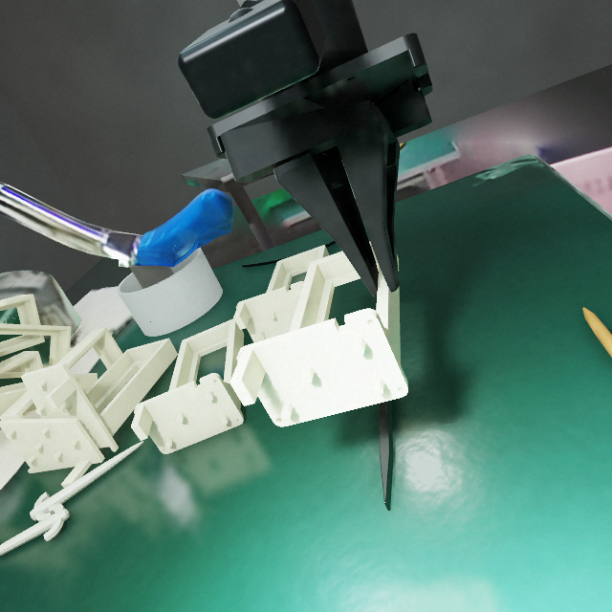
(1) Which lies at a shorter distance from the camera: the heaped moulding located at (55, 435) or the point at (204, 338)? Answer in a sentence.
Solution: The heaped moulding located at (55, 435) is nearer the lens.
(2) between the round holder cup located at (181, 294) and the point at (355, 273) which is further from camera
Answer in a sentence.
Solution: That would be the round holder cup located at (181, 294).
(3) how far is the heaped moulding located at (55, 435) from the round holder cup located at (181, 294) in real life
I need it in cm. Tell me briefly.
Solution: About 18.9cm, straight-line.
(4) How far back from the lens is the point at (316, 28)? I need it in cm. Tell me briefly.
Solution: Roughly 18.3cm.
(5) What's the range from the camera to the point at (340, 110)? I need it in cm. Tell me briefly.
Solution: 23.7cm.
